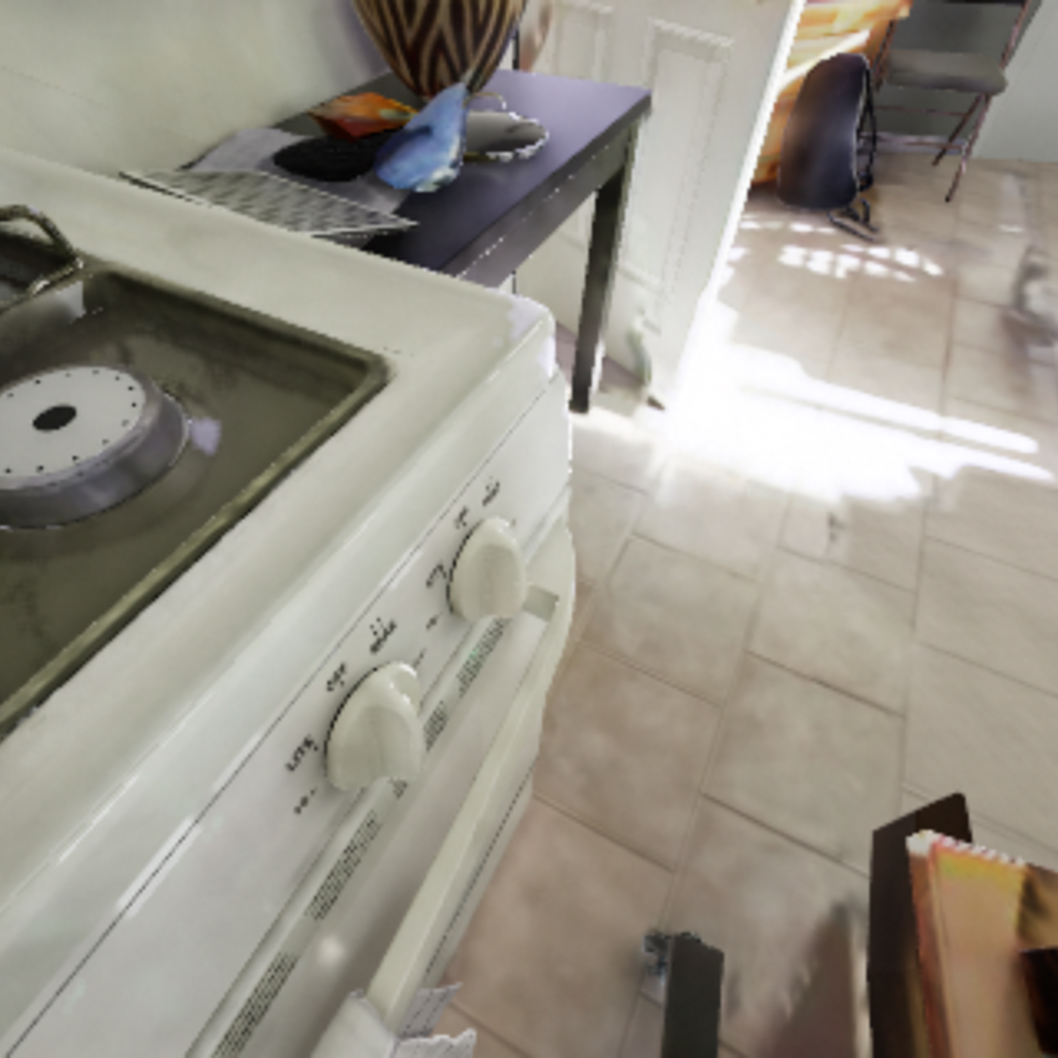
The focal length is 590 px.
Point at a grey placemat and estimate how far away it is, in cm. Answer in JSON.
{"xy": [252, 157], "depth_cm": 89.4}
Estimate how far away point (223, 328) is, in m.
0.331
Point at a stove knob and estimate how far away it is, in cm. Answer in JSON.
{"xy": [484, 593], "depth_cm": 28.9}
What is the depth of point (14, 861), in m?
0.146
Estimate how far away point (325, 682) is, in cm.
21.7
